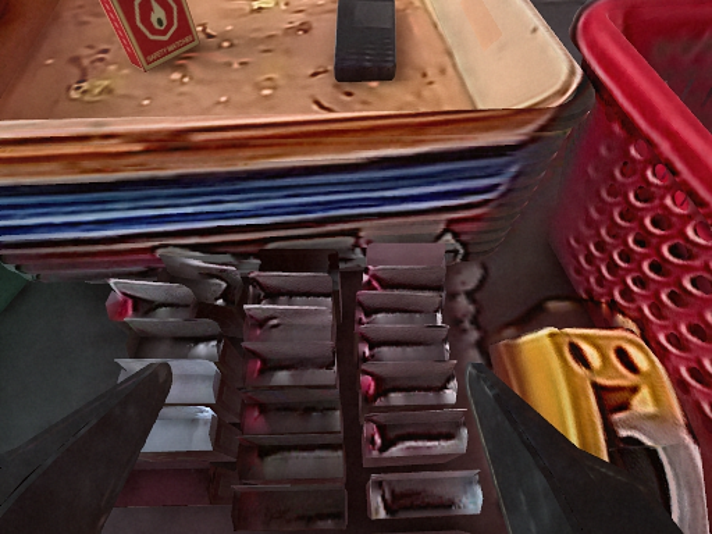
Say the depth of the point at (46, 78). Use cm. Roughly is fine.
30 cm
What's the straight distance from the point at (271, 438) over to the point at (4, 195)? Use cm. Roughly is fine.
21 cm
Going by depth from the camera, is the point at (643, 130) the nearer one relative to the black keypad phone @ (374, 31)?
yes
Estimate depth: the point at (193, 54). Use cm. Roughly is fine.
32 cm
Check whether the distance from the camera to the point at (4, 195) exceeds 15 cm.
yes
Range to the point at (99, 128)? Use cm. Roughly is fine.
17 cm
